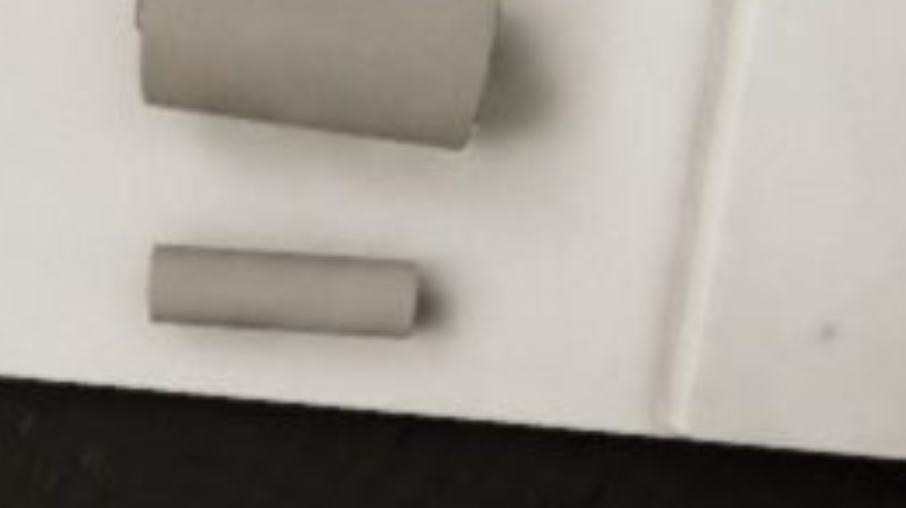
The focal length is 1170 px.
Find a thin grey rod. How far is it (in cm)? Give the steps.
Position in the image: (330, 282)
Edge pixels: (147, 282), (416, 300)
Apparent size = sqrt((416 - 147)^2 + (300 - 282)^2) = 270 px
Actual size ≈ 5.0 cm
Depth = focal length * actual size / apparent size = 1170 * 5.0 / 270 = 21.7 cm
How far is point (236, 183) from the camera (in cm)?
22.8
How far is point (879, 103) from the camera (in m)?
0.211
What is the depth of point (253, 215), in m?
0.229
